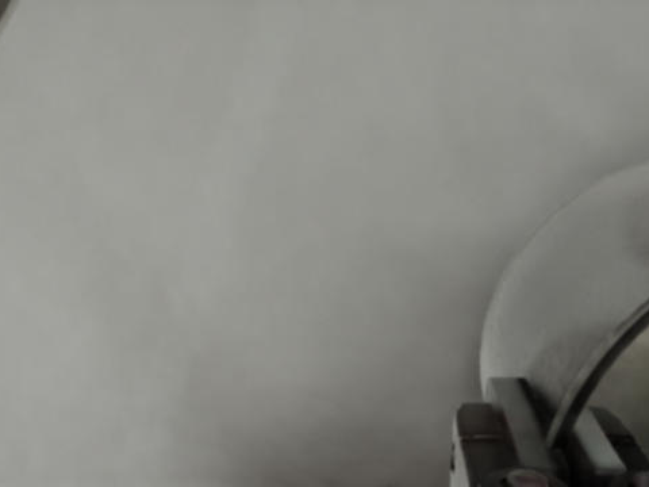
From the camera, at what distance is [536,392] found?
0.506 ft

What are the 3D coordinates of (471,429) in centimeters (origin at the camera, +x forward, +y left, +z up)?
(14.9, -2.4, -3.0)

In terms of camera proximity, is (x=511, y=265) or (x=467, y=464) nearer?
(x=467, y=464)

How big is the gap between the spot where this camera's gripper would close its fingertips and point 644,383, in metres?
0.050

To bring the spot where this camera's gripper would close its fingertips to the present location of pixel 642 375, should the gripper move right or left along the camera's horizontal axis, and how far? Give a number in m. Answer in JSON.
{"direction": "right", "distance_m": 0.034}

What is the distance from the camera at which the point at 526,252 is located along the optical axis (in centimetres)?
18.9

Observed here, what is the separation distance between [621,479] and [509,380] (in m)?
0.037

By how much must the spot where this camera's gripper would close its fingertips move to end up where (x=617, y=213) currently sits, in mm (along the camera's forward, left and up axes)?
(2, -18, 39)

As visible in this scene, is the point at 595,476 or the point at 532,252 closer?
the point at 595,476

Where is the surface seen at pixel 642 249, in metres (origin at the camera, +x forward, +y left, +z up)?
(0.150, -0.052, -0.001)

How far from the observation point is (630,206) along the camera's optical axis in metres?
0.168

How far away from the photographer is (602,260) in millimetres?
157

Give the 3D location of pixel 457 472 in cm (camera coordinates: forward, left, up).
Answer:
(14.7, -2.2, -3.7)

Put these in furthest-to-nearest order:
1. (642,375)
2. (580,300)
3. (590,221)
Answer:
(642,375) → (590,221) → (580,300)

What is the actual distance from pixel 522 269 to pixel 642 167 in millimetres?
32

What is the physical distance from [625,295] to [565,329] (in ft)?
0.044

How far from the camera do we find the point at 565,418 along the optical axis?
0.439 ft

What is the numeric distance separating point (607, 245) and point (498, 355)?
0.113ft

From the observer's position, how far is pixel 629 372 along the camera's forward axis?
0.202 metres

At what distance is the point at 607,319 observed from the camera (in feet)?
0.464

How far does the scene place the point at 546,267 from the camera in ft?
0.573

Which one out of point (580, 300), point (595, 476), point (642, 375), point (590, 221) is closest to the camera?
point (595, 476)

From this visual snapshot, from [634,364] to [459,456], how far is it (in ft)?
0.241

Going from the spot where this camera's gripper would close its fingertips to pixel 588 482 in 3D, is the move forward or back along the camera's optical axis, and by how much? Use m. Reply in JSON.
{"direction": "back", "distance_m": 0.038}

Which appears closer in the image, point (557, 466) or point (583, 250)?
point (557, 466)

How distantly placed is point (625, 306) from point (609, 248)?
0.84 inches

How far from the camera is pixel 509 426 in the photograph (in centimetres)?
14.2
